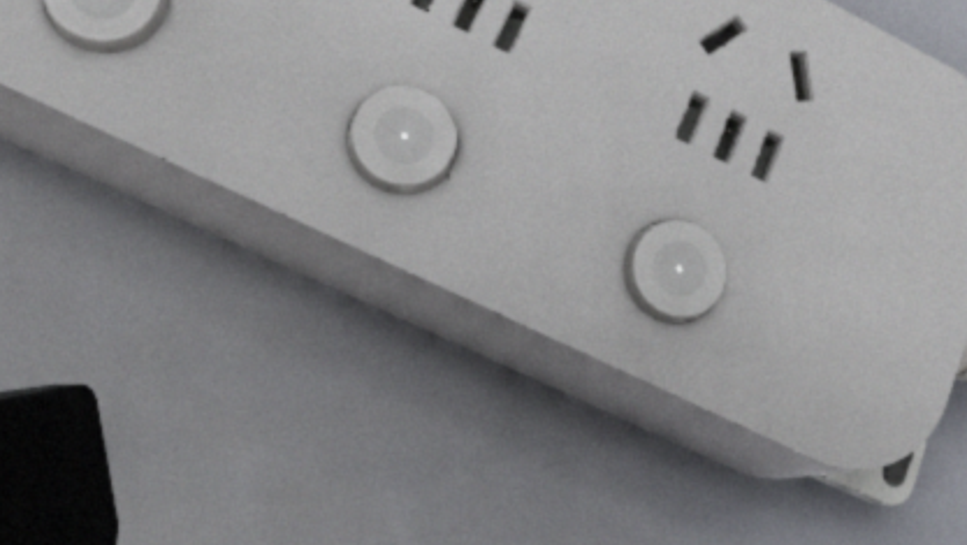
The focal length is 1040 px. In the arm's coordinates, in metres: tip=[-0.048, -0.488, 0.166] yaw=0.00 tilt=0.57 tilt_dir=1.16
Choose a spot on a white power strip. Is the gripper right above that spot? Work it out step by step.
White power strip: at (752, 144)
Going straight down, the gripper lands at: (492, 452)
Offset right in the picture ~ 0.033 m
Offset up in the picture ~ 0.045 m
Picture right, in the arm's axes = (cos(yaw), sin(yaw)) = (cos(0.00), sin(0.00)) = (1.000, 0.000)
Picture up, in the arm's axes = (-sin(yaw), cos(yaw)) = (0.000, 1.000)
Move = offset right * picture right + offset up * picture up = 0.033 * (1.000, 0.000) + 0.045 * (0.000, 1.000) = (0.033, 0.045) m
Target = tip + move = (-0.048, -0.488) + (0.033, 0.045) = (-0.015, -0.443) m
Length of the move = sqrt(0.033**2 + 0.045**2) = 0.056 m
Lined up (within 0.02 m)? 0.056 >= 0.02, so no
